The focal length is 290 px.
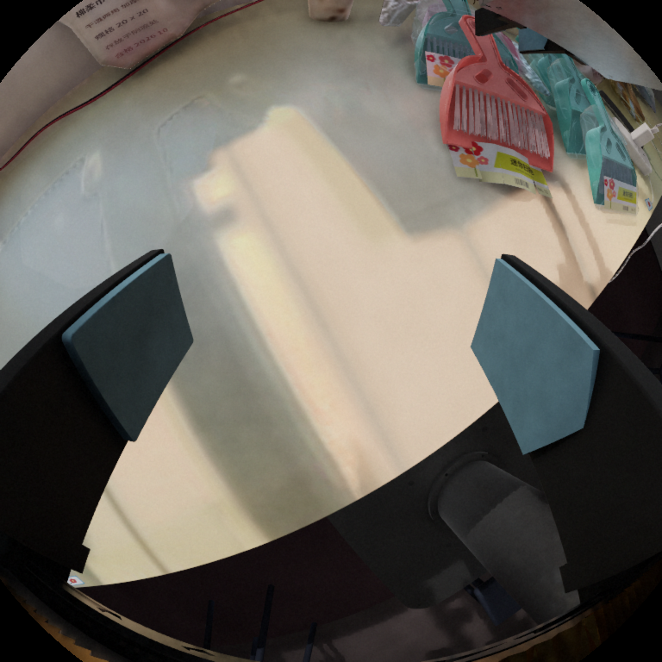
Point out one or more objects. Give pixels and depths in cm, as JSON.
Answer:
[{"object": "coral red brush", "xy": [491, 68], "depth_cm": 15.9}, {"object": "paper label card", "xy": [515, 166], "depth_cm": 19.0}]

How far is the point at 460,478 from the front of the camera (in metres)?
0.453

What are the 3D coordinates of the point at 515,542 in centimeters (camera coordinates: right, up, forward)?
(24.5, -28.2, 24.9)

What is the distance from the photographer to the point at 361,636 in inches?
32.18

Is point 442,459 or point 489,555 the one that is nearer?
point 489,555

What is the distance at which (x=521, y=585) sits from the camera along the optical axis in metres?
0.193

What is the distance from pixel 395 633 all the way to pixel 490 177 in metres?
1.786

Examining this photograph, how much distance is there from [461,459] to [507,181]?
49.9 centimetres

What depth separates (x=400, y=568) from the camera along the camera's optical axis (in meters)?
0.469

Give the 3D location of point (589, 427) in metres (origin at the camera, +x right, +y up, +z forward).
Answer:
(0.043, -0.016, 0.032)

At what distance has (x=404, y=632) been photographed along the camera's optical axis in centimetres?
83.1

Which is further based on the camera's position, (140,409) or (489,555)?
(489,555)

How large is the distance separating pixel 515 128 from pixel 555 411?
286 millimetres

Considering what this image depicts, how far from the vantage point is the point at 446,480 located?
481 millimetres

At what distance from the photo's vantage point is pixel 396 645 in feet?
2.684

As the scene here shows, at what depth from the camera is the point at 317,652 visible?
0.788 metres

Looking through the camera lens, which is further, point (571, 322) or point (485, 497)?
point (485, 497)

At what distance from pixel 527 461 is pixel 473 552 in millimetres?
298
